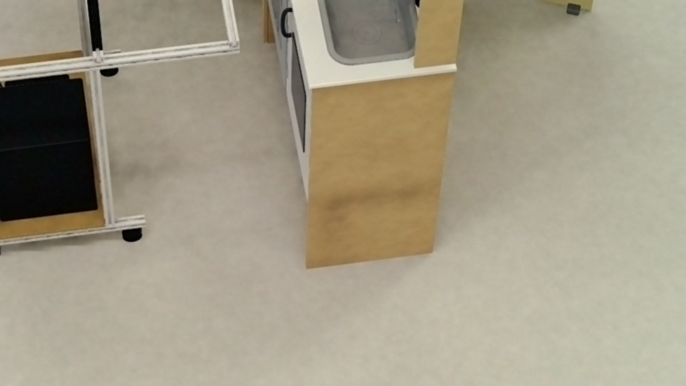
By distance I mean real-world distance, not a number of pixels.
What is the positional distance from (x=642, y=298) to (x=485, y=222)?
0.376 metres

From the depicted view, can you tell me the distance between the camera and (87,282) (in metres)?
4.757

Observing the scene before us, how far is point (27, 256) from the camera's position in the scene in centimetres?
478.8

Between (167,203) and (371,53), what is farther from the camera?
(167,203)

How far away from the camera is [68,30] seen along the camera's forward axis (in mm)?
5117

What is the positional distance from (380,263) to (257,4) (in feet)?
2.434

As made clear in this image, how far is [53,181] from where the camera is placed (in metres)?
4.633

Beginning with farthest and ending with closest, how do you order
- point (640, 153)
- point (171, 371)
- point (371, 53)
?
point (640, 153), point (171, 371), point (371, 53)

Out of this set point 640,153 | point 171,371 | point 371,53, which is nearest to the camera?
point 371,53

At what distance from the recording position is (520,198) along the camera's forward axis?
4908 millimetres

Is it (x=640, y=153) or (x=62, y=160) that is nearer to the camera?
(x=62, y=160)

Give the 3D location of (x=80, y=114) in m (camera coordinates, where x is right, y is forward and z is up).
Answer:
(-0.531, 4.566, 0.159)

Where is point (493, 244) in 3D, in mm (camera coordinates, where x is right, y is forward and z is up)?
(323, 4840, -111)

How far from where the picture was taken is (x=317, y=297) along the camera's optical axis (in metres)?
4.754

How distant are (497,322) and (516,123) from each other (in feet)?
1.685

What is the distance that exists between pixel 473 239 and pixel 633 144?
44.4cm

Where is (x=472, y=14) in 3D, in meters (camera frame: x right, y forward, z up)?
(0.298, 5.179, 0.410)

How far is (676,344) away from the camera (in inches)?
185.82

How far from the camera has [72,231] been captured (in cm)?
473.7

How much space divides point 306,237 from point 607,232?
66.7 centimetres

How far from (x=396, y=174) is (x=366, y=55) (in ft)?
1.017

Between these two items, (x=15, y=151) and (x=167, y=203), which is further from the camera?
(x=167, y=203)

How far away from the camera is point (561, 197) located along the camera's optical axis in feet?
16.116
